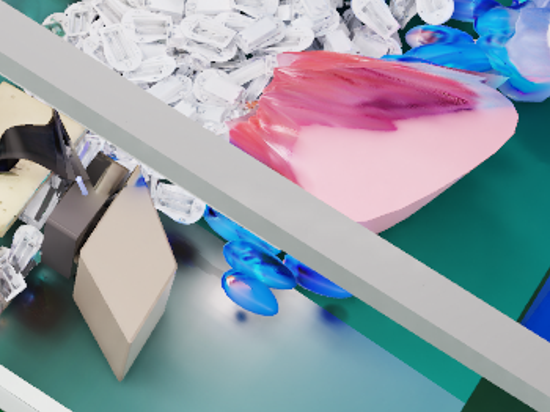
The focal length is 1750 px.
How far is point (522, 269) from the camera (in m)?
2.585
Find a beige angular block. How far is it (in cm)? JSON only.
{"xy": [137, 250], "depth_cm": 236.3}
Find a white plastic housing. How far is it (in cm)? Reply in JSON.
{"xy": [255, 0], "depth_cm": 259.9}
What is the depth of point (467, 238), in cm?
259.4
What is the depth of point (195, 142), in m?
1.375
